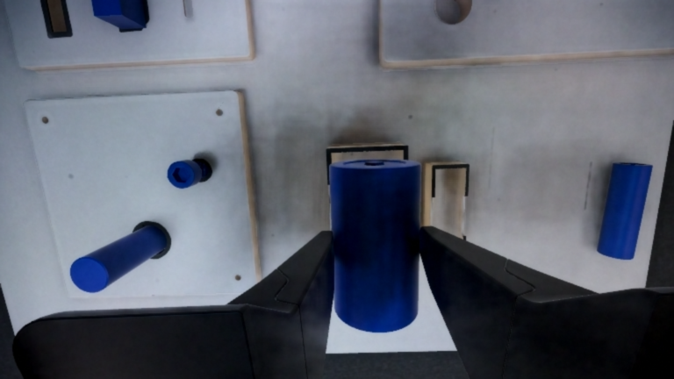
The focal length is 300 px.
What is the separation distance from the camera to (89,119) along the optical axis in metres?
0.15

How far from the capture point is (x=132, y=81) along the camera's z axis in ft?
0.51

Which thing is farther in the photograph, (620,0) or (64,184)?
(64,184)

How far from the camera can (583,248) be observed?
169 millimetres

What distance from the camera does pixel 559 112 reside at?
155 mm

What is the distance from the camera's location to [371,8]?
147 millimetres

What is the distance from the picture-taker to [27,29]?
14.4cm

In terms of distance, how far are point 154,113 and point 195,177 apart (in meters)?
0.04

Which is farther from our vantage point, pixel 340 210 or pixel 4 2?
pixel 4 2

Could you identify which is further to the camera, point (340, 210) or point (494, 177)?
point (494, 177)

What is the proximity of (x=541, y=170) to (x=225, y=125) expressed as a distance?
0.17 meters

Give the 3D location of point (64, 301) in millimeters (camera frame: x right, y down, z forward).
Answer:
(-167, 68, 182)

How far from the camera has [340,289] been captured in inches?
4.23

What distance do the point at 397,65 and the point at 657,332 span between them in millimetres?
136

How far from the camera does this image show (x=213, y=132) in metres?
0.15

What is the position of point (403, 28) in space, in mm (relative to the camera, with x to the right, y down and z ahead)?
(30, -74, 136)

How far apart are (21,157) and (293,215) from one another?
6.07 inches
